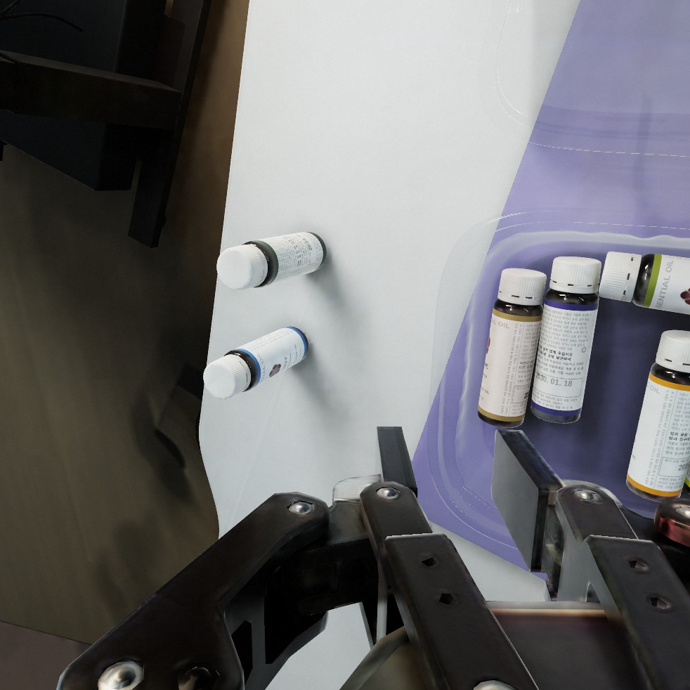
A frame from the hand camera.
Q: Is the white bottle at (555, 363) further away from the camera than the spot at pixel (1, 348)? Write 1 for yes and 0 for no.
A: 0
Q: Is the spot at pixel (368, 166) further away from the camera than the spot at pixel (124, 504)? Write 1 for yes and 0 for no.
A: 0
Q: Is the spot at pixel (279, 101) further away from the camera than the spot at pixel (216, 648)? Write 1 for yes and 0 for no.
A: 1
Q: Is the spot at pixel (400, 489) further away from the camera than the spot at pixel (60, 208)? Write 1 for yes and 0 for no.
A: 0
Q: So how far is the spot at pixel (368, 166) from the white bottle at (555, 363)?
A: About 14.4 centimeters
